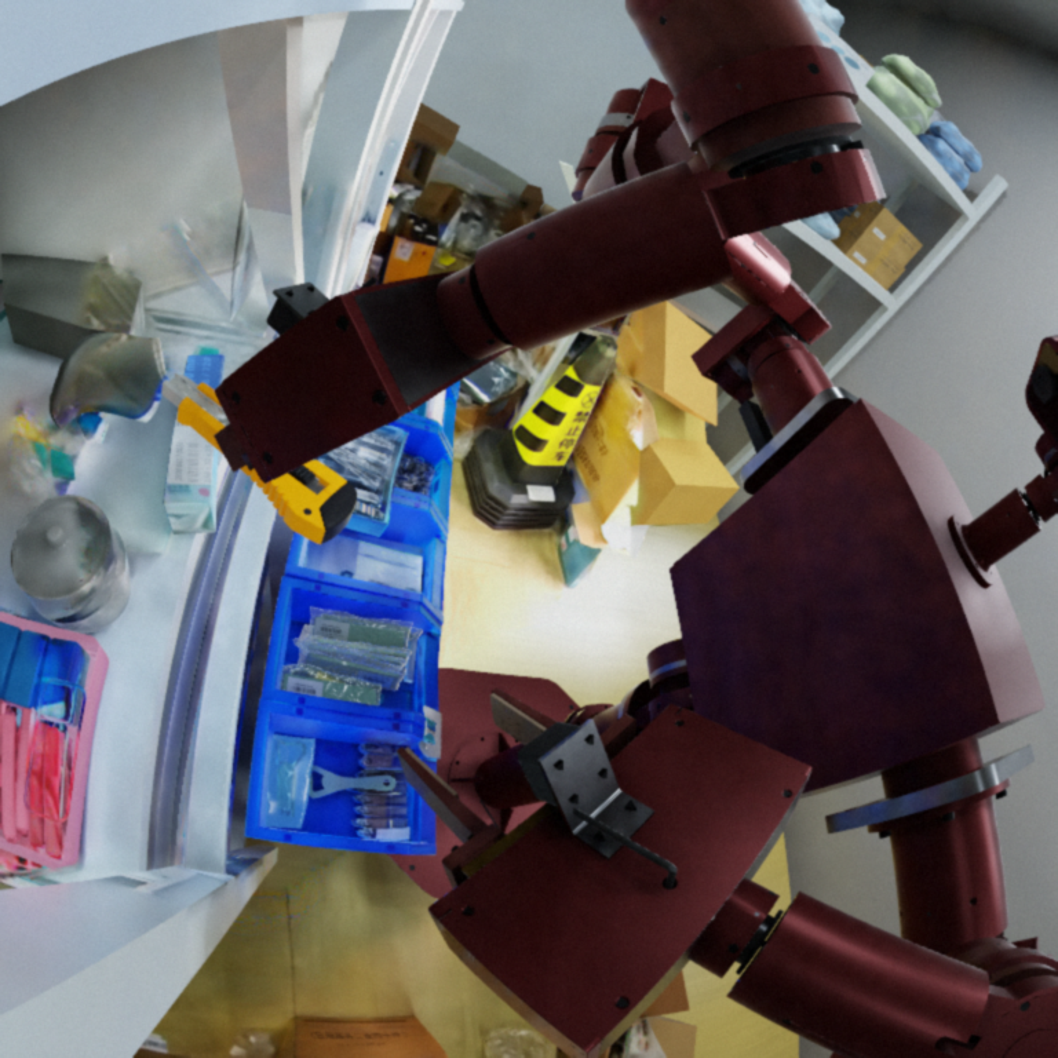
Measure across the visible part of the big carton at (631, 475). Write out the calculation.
Physical span ~ 50.6 cm
Edges: (576, 443), (709, 520)
Span in pixels = sqrt((709 - 576)**2 + (520 - 443)**2) = 154 px
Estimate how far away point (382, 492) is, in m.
0.551
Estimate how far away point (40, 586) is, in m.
0.215
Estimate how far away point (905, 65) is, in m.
0.823
